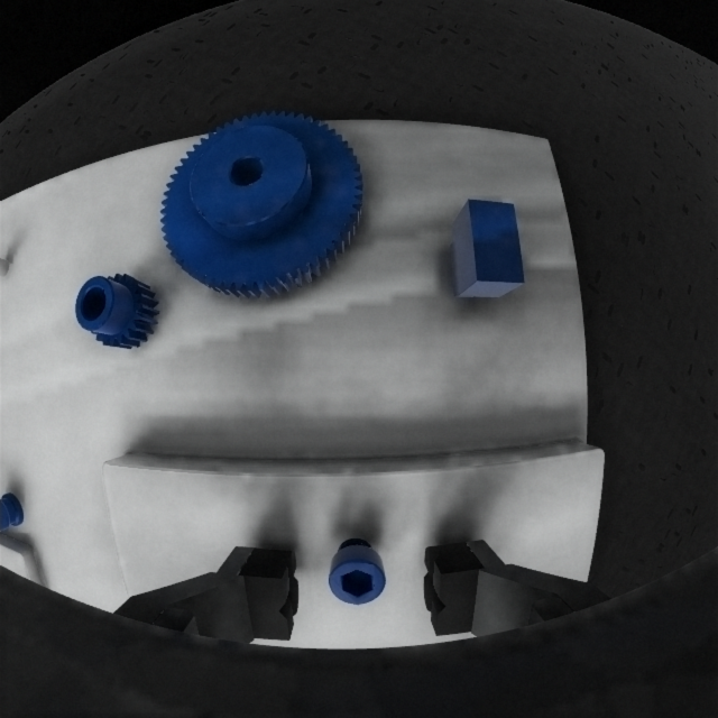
Along the camera's viewing axis, the large blue gear near <277, 235> is 92 millimetres out.
Measured from the camera, the small blue gear near <98, 312> is 87 millimetres away.
The picture puts point <619, 301> at a depth of 111 millimetres.
Going straight from the large blue gear near <277, 235> to the small blue cylinder near <350, 562> covers 84 millimetres.
In camera coordinates, point <219, 244> has a depth of 92 millimetres.
